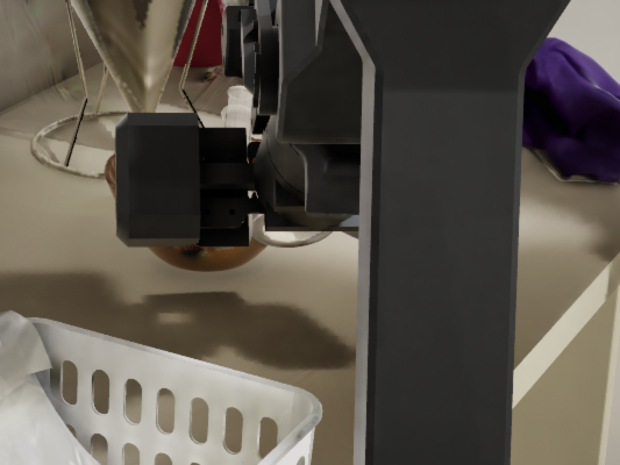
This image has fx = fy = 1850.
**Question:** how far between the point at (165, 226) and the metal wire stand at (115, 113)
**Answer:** 45.2 cm

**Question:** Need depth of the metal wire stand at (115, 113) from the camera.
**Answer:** 130.5 cm

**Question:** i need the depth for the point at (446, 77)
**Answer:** 47.1 cm

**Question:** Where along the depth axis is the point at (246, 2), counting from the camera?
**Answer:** 125.3 cm

